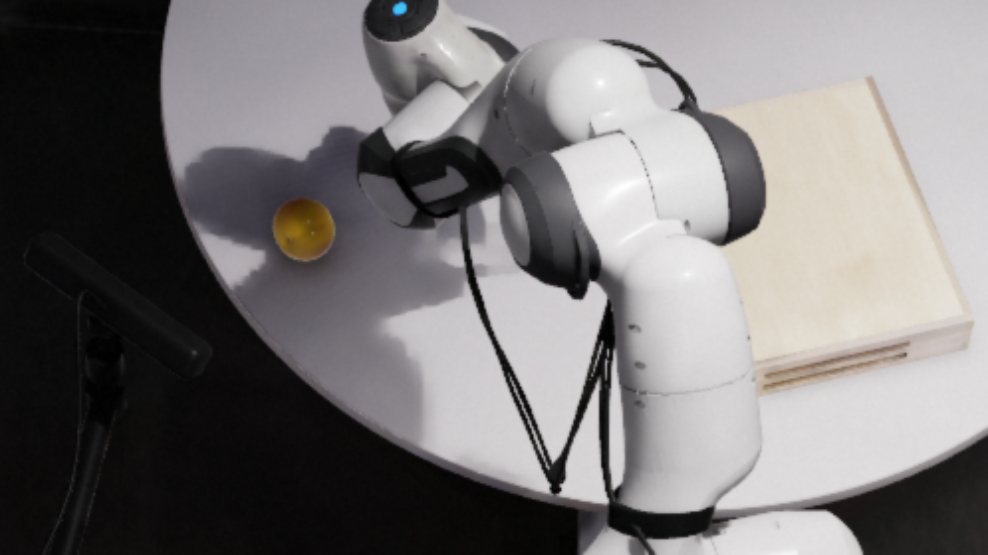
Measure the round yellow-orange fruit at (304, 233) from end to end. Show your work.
Actual size ≈ 6.1 cm
Endpoints: (304, 198), (304, 261)
Size in the image = 261 - 198 = 63 px
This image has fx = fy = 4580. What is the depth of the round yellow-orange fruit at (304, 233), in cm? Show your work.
Depth = focal length × actual size / size in the image = 4580 × 6.1 / 63 = 443.5 cm
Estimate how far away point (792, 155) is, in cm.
449.6
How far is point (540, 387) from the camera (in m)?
4.384
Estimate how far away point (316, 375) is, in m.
4.366
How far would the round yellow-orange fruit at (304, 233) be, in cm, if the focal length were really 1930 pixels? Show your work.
Depth = focal length × actual size / size in the image = 1930 × 6.1 / 63 = 186.9 cm
